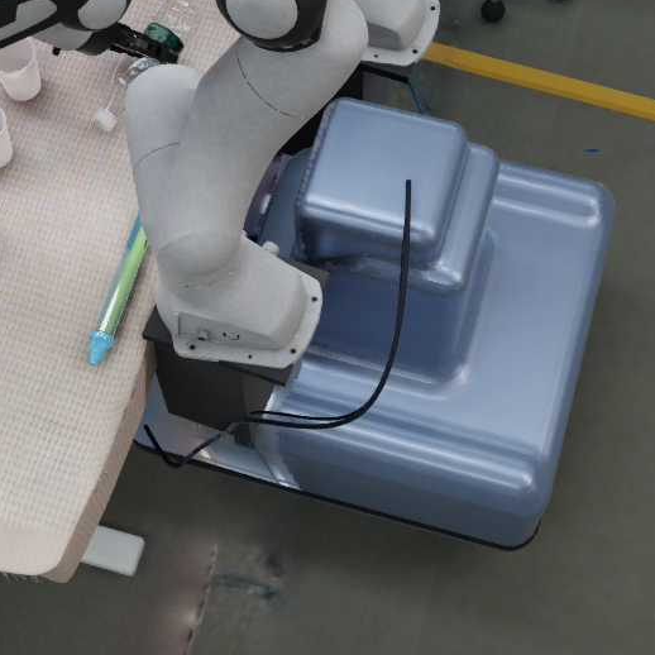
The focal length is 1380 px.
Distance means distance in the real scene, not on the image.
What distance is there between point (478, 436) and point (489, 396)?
0.071 metres

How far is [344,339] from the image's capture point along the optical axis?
85.84 inches

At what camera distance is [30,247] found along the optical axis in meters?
1.898

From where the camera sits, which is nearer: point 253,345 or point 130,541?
point 253,345

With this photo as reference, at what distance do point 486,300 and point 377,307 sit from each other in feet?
0.913

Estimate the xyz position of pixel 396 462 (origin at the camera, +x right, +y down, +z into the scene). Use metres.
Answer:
(0.106, 0.208, 2.134)

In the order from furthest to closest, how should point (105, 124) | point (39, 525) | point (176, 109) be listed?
point (105, 124) > point (39, 525) > point (176, 109)

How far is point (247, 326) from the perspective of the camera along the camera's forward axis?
1.761 metres

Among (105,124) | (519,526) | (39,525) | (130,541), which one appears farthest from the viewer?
(130,541)

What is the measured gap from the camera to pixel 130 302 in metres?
1.863

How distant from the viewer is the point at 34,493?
1755 mm

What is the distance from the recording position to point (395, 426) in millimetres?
2149

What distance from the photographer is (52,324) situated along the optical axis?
185.1 cm

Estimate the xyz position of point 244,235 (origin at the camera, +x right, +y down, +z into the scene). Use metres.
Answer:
(-0.109, -0.121, 1.819)

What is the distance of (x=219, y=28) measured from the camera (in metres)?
2.043

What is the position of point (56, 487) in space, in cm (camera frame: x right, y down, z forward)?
(-34.7, 20.5, 175.8)

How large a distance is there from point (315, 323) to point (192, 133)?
0.450 meters

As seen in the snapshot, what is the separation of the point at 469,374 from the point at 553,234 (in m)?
0.292

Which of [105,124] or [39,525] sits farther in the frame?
[105,124]

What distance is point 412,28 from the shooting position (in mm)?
1983

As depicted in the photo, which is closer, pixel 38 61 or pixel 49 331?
pixel 49 331

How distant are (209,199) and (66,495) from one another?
1.638 ft

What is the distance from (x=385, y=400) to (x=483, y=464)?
0.617ft
